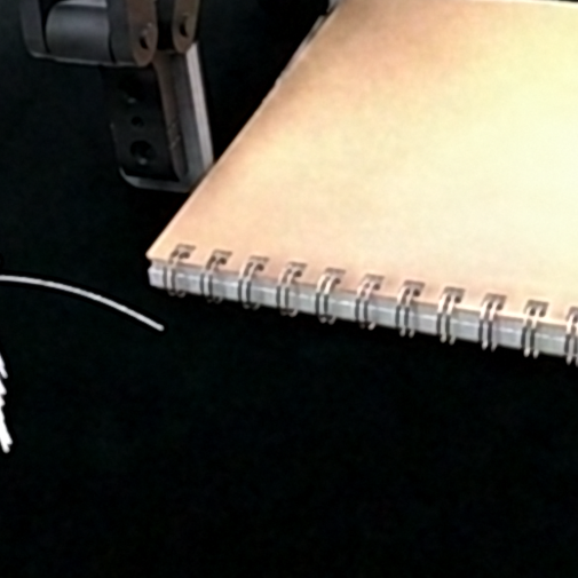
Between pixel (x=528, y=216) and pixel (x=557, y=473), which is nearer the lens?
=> pixel (x=557, y=473)
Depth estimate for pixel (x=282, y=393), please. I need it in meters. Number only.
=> 0.264
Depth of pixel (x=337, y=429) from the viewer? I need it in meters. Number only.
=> 0.254
